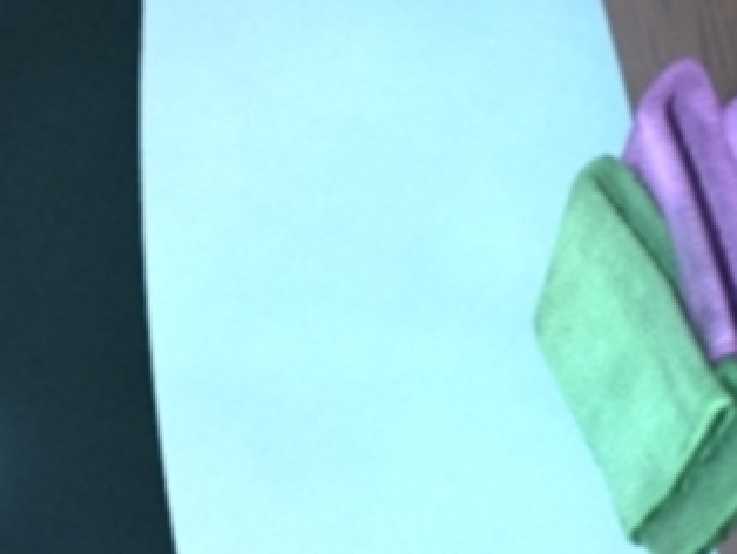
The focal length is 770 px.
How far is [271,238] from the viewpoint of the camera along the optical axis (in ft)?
1.630

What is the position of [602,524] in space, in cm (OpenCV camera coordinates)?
(14.4, 15.5, 44.6)

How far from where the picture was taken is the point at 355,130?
51.5 cm

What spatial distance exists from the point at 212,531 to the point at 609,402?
269 mm

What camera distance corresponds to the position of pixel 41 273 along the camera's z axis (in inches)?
19.68

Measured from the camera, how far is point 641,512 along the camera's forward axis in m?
0.270

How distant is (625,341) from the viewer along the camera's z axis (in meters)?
0.290

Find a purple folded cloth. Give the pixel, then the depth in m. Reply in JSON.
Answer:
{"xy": [724, 203], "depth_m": 0.277}

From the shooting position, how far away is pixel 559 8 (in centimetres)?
53.9

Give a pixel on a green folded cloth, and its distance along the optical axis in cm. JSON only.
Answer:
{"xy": [733, 444], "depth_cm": 23.9}

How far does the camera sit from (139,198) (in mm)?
511

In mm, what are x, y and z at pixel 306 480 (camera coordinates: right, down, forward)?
(-40, 123, 457)

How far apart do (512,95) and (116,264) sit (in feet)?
0.964

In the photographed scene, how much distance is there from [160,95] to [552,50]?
0.922 ft

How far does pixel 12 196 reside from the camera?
51.5cm
